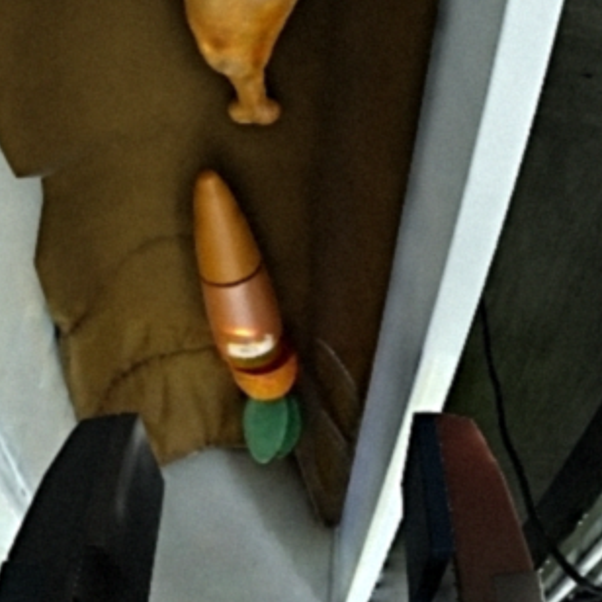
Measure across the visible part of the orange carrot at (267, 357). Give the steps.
True size ≈ 3.4 cm
Edges: (231, 369), (294, 349)
Apparent size = √((294 − 231)² + (369 − 349)²) = 66 px
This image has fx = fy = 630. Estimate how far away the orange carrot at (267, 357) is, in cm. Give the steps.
Distance from the camera = focal length × true size ÷ apparent size = 630 × 3.4 ÷ 66 = 32.5 cm
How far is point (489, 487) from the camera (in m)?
0.094
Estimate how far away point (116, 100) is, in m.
0.233
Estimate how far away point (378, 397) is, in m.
0.256
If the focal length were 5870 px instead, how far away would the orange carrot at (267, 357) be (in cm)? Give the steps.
Distance from the camera = focal length × true size ÷ apparent size = 5870 × 3.4 ÷ 66 = 302.4 cm
